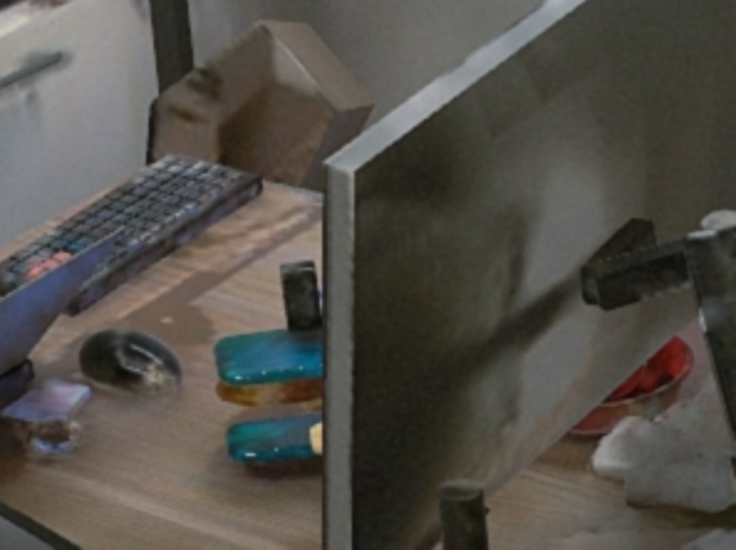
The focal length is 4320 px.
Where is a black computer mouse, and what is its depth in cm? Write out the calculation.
Location: (157, 362)
Endpoints: (79, 364), (180, 364)
Apparent size = 180 - 79 = 101 px
Physical size ≈ 9.4 cm
Depth = focal length · physical size / apparent size = 4320 · 9.4 / 101 = 402.1 cm
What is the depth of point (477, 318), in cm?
317.3
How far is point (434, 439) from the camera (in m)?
3.184
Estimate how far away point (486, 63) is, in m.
3.167
